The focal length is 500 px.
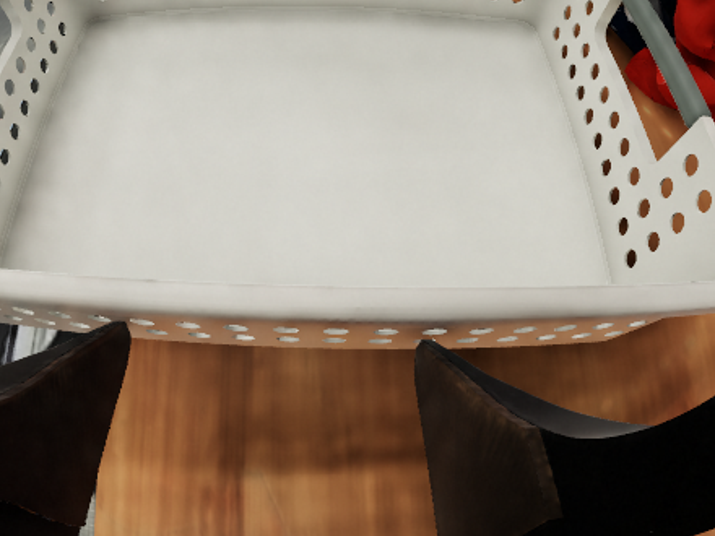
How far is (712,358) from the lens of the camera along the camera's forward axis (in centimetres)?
18.9

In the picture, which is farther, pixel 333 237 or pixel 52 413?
pixel 333 237

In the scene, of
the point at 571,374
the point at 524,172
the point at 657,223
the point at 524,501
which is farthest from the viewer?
the point at 524,172

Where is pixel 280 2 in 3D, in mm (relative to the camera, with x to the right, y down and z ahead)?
(-41, -147, 245)

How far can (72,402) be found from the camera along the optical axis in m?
0.100

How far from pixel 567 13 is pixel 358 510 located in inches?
12.40

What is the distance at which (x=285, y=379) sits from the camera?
20.2cm

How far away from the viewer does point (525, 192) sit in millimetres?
212

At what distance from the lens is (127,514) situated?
0.179 m

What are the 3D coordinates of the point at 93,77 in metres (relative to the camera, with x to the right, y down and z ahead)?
(-0.139, -0.100, 0.222)

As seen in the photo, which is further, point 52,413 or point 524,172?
point 524,172

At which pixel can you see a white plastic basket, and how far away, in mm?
(426,203), 206 mm

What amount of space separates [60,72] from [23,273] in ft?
0.584

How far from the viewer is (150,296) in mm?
101

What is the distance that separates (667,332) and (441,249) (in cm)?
11.5

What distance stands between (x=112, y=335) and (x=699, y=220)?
19.0 centimetres

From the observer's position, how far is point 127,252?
0.613 ft

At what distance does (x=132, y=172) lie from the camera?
0.661ft
